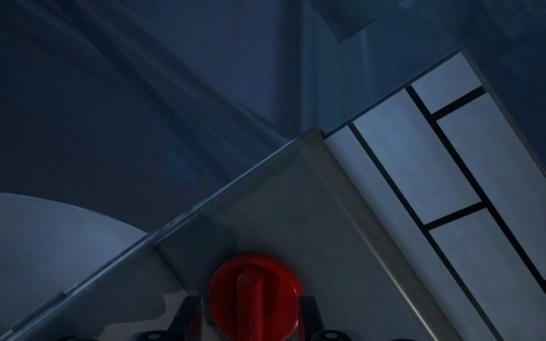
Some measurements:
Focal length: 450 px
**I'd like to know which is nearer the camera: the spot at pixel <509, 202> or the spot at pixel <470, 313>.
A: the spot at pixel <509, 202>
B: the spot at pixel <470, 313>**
A

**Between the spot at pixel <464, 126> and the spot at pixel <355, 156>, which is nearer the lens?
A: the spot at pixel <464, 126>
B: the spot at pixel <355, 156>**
A

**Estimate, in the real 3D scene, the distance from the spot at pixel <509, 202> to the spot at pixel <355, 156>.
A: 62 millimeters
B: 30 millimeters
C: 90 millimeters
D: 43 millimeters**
A

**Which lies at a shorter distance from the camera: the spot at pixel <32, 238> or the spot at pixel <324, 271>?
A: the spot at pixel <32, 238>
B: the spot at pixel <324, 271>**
B

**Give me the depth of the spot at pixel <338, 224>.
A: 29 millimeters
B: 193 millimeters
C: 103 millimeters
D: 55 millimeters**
B

